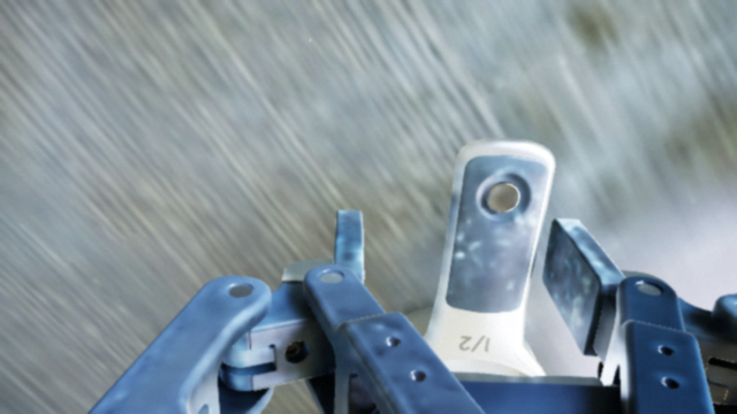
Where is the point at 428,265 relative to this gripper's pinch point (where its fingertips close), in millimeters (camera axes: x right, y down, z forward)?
(-4, 11, 30)

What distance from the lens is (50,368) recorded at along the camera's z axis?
22.3cm

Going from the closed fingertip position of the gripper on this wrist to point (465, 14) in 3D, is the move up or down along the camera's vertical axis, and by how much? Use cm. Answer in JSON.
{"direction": "up", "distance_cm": 6.6}

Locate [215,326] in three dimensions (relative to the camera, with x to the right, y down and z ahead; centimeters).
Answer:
(-2.8, 2.2, 10.4)

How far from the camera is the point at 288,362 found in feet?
0.394

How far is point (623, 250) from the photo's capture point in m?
0.198

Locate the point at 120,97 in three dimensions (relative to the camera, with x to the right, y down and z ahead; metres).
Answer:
(-0.077, -0.034, 0.179)

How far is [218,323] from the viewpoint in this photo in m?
0.105

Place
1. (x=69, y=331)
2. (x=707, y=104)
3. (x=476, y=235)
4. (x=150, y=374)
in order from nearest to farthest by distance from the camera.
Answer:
1. (x=150, y=374)
2. (x=476, y=235)
3. (x=707, y=104)
4. (x=69, y=331)

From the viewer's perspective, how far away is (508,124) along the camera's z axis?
18.1 cm

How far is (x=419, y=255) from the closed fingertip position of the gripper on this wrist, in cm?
3.0

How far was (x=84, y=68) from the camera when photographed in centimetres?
17.5

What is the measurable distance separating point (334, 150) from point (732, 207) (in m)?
0.134

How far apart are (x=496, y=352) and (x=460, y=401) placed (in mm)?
96

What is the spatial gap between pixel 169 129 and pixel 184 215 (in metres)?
0.030

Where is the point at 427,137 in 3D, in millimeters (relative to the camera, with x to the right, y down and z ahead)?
(19, -22, 183)

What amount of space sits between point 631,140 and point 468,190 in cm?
6.8

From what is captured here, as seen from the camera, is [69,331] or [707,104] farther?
[69,331]

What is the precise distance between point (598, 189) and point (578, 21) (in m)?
0.055

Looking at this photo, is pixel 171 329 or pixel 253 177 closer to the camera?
pixel 171 329

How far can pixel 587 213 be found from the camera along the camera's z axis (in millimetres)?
193

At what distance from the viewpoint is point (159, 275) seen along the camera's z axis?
0.205m

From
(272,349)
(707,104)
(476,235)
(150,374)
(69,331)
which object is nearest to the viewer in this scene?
(150,374)

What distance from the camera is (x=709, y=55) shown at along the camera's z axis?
171mm

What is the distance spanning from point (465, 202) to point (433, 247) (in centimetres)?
5.0

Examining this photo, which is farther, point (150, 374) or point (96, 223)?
point (96, 223)

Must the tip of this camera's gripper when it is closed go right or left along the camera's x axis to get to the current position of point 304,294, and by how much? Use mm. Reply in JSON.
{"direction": "left", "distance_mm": 38}
